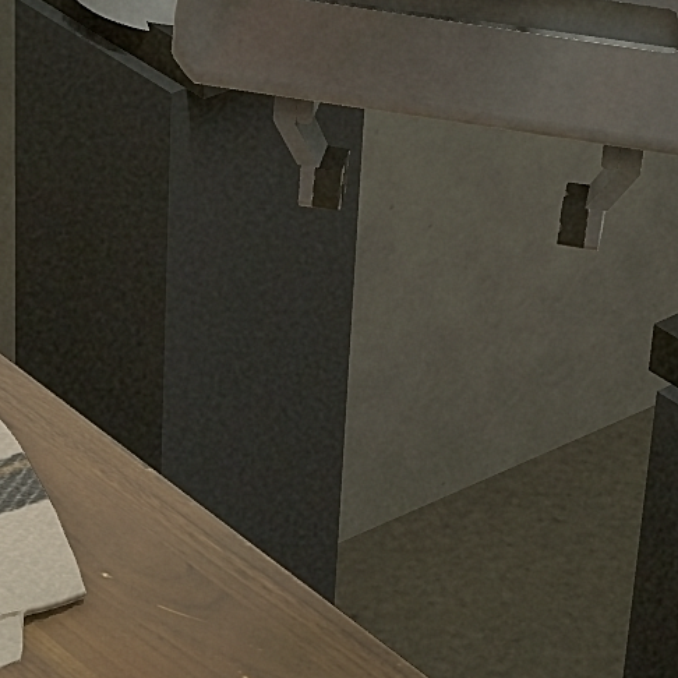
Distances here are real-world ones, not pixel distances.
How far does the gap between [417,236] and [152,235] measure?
100.7 centimetres

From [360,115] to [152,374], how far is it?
186 mm

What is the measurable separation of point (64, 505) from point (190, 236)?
0.411 metres

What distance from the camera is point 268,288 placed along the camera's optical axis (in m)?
1.905

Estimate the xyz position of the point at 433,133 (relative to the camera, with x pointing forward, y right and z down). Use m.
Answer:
(2.791, 0.078, -0.170)

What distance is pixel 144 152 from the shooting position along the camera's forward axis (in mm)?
1822

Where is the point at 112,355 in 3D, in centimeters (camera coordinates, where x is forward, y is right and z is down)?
(191.3, -12.9, 0.9)

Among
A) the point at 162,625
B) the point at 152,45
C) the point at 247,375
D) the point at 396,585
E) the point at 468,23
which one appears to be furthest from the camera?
the point at 396,585

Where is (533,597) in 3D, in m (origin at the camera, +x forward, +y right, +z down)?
(2.883, 0.166, 0.221)

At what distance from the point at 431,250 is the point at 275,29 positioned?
1714 millimetres

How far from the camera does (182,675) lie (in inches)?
53.44

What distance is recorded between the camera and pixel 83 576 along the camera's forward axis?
1.411 metres

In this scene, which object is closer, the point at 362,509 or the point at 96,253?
the point at 96,253

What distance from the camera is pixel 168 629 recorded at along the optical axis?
1.383 meters

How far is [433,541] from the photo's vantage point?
115.95 inches

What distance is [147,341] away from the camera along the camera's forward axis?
1.880 m

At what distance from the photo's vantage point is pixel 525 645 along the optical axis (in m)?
2.826

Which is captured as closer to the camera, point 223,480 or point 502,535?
point 223,480

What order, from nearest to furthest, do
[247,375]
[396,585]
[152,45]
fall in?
[152,45] → [247,375] → [396,585]

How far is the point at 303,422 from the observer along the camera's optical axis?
6.489 ft

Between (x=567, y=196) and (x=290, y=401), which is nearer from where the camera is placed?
(x=567, y=196)

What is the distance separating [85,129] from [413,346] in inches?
41.68

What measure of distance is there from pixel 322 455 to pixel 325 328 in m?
0.090
